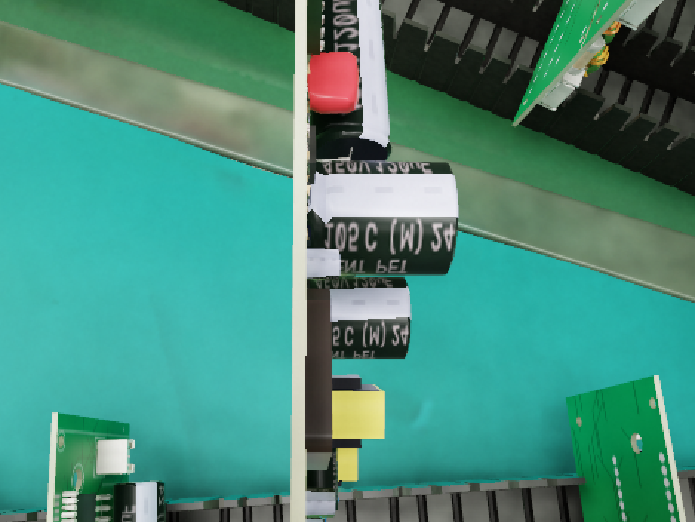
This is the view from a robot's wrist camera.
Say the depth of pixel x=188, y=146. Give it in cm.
31.3 cm

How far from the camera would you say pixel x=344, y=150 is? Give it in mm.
145 mm

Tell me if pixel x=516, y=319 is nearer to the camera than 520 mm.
yes

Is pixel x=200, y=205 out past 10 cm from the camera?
yes

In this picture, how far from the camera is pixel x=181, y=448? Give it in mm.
278 mm

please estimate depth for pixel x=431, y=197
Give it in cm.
13.1 cm

